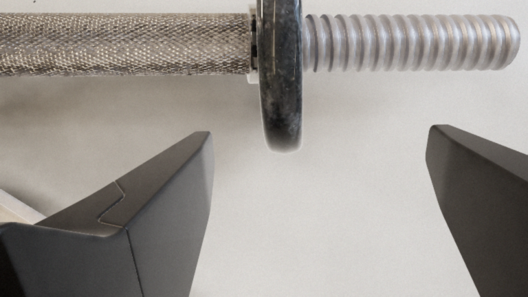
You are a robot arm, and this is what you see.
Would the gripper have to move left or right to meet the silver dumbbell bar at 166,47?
left
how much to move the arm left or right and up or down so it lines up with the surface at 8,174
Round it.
left by 14 cm, then down by 6 cm
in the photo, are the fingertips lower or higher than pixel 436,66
lower
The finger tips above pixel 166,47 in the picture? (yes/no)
no
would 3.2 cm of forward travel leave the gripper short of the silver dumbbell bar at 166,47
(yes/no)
yes
